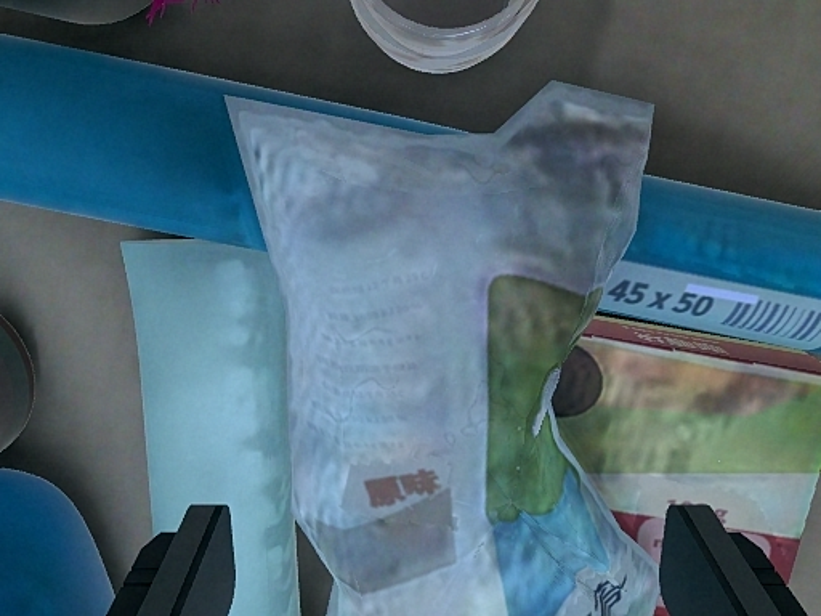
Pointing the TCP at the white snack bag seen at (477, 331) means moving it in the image up.
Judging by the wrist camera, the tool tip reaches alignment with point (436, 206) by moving up.
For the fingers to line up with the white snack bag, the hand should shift 0.9cm right.
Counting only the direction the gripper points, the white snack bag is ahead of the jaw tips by 4.6cm.
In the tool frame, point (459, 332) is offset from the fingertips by 0.5cm right, 2.5cm up and 4.6cm forward.
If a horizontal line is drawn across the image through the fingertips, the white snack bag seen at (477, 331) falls above it.
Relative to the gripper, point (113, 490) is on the left.
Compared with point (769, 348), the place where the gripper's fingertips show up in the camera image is lower.
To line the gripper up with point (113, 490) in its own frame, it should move 11.5cm left and 5.9cm down.
